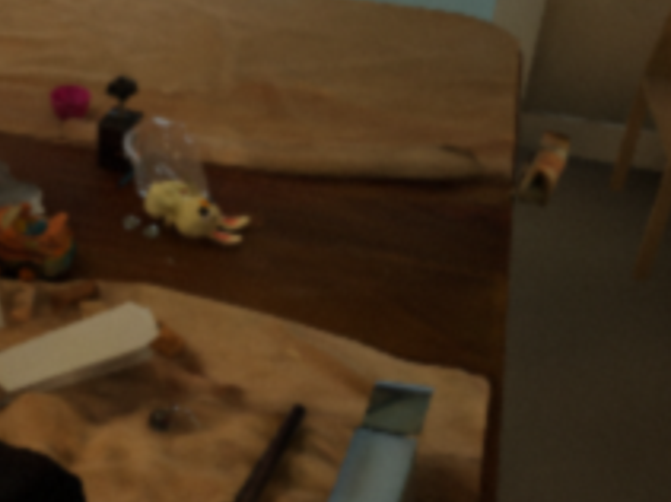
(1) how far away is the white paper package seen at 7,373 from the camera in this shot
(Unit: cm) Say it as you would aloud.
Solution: one hundred twenty-one centimetres
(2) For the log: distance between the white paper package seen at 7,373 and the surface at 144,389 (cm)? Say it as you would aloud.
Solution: fifteen centimetres
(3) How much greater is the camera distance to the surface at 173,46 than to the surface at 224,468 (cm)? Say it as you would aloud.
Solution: seventy-seven centimetres
